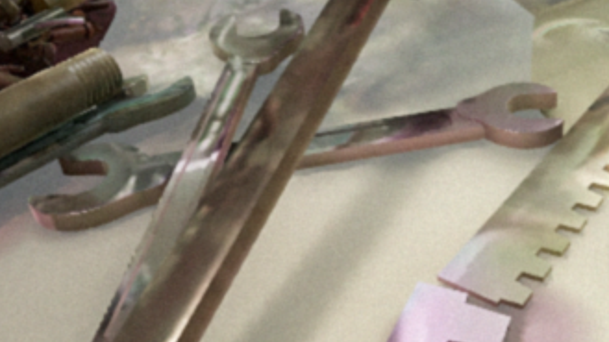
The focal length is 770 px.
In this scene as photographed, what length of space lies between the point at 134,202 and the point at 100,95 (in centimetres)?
4.8

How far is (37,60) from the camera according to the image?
271 mm

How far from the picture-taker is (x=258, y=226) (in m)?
0.16

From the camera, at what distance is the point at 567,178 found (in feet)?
0.66

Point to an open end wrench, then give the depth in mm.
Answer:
(350, 139), 226 mm

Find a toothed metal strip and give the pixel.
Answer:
(509, 226)

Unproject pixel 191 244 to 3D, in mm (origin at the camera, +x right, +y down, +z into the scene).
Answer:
(-22, 14, 157)

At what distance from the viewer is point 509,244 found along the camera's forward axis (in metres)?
0.18

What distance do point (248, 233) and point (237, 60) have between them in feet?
0.37

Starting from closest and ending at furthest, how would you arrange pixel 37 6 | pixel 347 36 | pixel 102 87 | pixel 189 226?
pixel 189 226, pixel 347 36, pixel 102 87, pixel 37 6

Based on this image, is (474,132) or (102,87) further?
(102,87)

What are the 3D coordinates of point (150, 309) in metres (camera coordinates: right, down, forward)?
(-0.028, 0.025, 0.149)

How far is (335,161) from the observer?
223mm

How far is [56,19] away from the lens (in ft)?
0.88

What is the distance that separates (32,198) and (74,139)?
0.079 ft

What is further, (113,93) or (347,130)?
(113,93)

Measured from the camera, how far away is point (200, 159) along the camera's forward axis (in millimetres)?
220

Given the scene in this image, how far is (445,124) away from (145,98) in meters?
0.10

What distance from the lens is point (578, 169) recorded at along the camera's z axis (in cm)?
20.4
